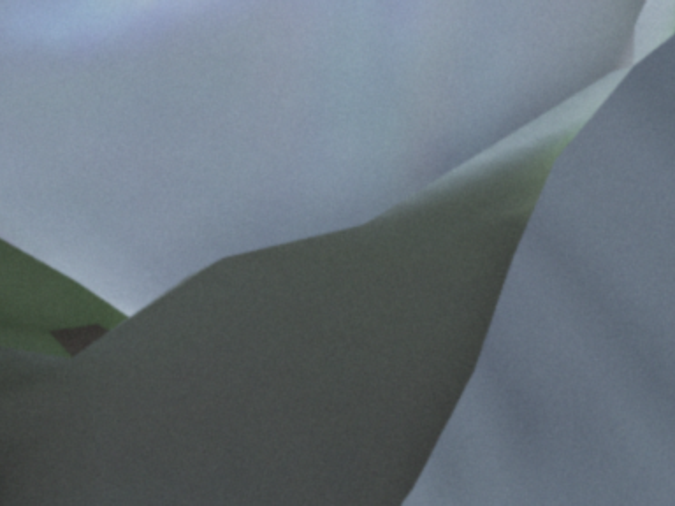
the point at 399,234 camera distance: 233 mm
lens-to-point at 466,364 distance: 218 mm
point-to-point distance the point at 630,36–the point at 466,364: 44 mm
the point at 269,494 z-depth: 244 mm
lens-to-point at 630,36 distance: 195 mm
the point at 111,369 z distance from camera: 284 mm
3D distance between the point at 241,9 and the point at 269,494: 62 mm
